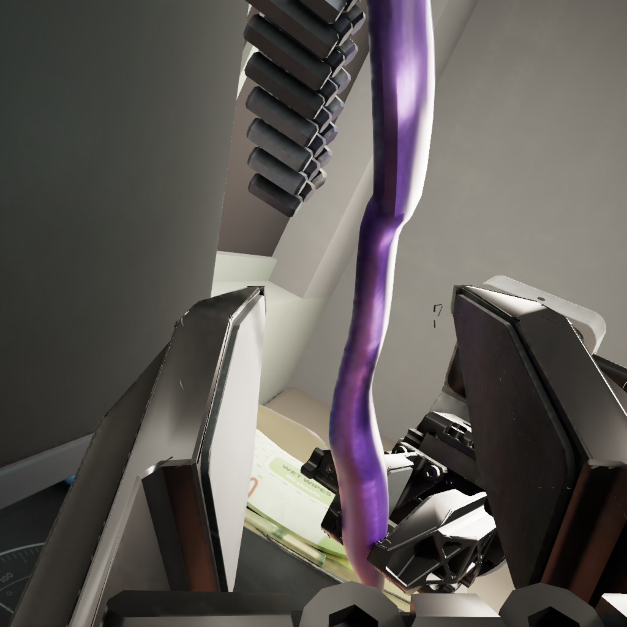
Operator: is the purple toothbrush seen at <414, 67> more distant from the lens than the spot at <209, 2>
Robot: no
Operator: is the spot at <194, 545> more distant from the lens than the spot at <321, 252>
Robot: no
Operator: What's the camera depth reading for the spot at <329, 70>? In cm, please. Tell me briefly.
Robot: About 6.4 centimeters.
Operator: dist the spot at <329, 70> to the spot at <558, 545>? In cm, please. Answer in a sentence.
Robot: They're about 5.8 centimeters apart.
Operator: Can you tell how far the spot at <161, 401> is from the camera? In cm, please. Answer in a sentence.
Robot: I'd estimate 6.4 centimeters.
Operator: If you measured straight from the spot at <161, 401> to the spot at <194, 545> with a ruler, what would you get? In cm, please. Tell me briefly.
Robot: Roughly 1.6 centimeters.
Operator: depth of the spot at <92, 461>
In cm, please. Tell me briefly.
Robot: Roughly 6.6 centimeters.
